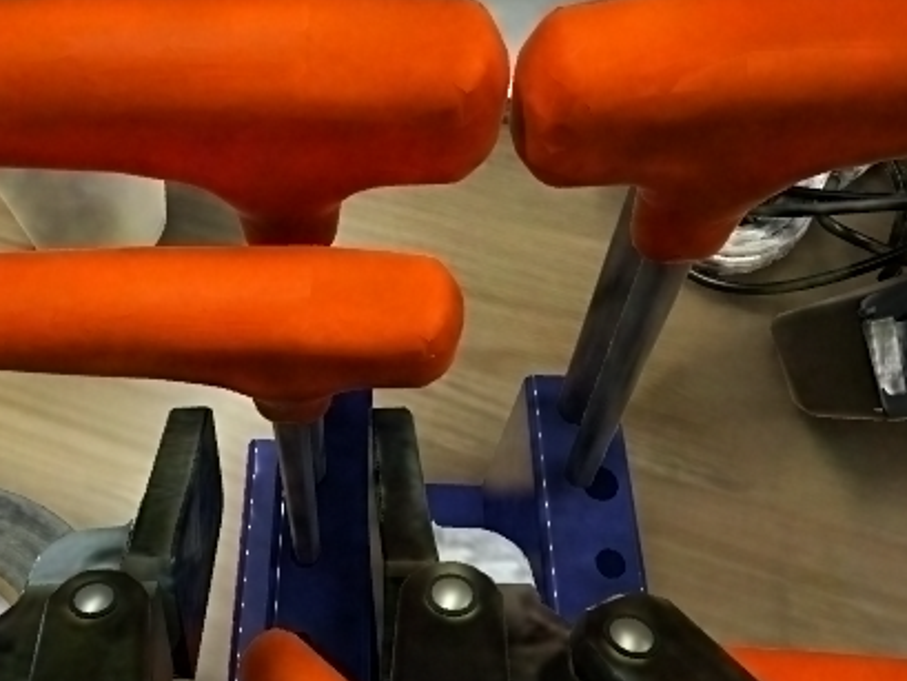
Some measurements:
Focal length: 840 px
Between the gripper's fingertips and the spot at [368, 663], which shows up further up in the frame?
The gripper's fingertips
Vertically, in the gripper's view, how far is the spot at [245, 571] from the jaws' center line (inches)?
Down by 3.9 inches
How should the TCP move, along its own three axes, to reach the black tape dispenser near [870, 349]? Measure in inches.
Right by 6.8 inches / down by 1.8 inches / forward by 4.5 inches
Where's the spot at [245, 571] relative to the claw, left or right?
Left
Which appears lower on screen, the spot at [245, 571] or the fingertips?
The spot at [245, 571]
